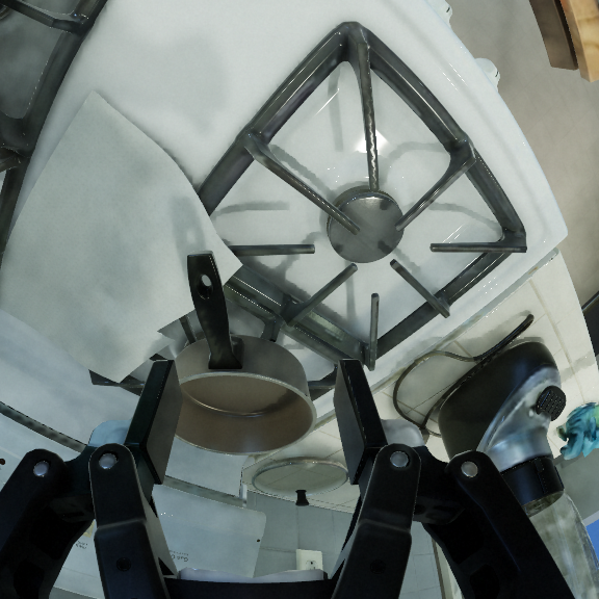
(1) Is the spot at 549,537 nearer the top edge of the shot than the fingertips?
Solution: no
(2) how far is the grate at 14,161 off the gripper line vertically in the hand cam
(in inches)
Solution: 2.7 in up
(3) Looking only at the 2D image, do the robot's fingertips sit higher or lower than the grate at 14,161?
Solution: lower
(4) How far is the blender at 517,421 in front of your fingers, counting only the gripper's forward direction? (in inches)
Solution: 4.4 in
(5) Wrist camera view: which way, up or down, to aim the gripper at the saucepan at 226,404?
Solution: down
